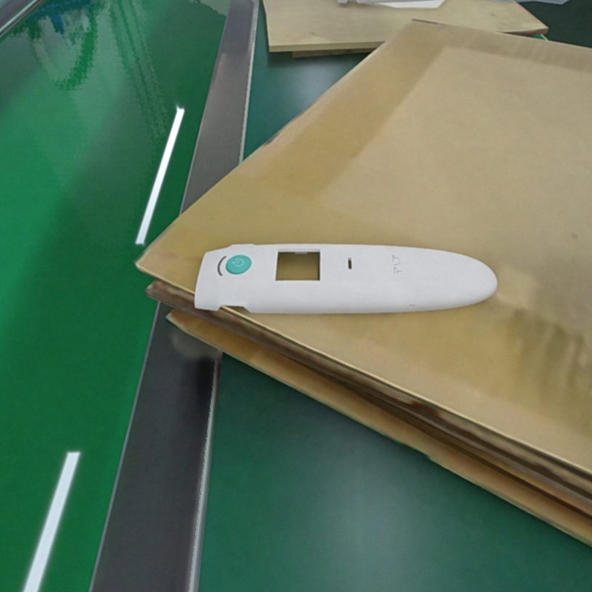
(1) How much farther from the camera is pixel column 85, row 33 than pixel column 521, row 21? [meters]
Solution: Approx. 0.10 m.
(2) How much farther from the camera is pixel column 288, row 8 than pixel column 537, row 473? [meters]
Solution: Approx. 0.39 m.
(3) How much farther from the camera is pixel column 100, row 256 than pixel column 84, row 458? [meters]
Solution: Approx. 0.09 m.
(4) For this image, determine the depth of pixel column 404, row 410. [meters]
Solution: Approx. 0.18 m.
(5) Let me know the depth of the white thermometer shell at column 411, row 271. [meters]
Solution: Approx. 0.19 m.
